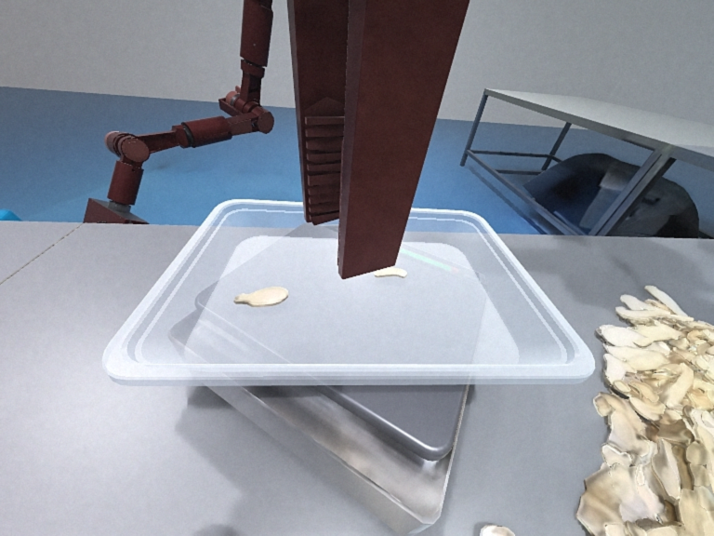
Q1. I need the depth offset of the mushroom slice at pixel (654, 331) relative to point (363, 125), please. Use inches. Round it. Just the number.
A1. 9

Q2. How distant is the mushroom slice at pixel (654, 331) from point (645, 308), in inches? Round it. Just the number.
A2. 2

Q3. How much distance separates the camera from point (707, 470), in inches? Round it. Just the number.
A3. 7

Q4. How far is point (127, 252) from me, looking through this camera, in inches? Round it. Just the number.
A4. 13

